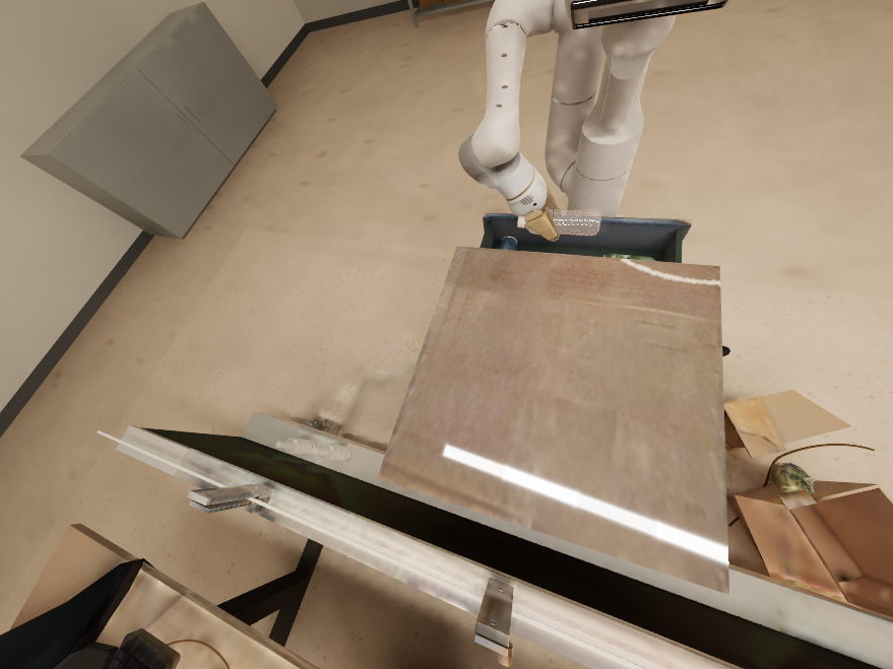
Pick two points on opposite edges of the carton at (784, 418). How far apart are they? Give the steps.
Actual size ≈ 15.1 cm
Endpoints: (780, 391), (789, 442)
Size in the image = sqrt((789 - 780)^2 + (442 - 391)^2) = 52 px
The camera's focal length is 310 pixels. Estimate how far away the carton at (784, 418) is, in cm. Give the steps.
Depth = focal length * actual size / size in the image = 310 * 15.1 / 52 = 90.0 cm
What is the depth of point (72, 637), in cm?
73.1
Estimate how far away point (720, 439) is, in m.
0.525
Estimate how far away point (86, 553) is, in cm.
87.3
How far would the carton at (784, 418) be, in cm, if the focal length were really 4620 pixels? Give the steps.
Depth = focal length * actual size / size in the image = 4620 * 15.1 / 52 = 1341.6 cm
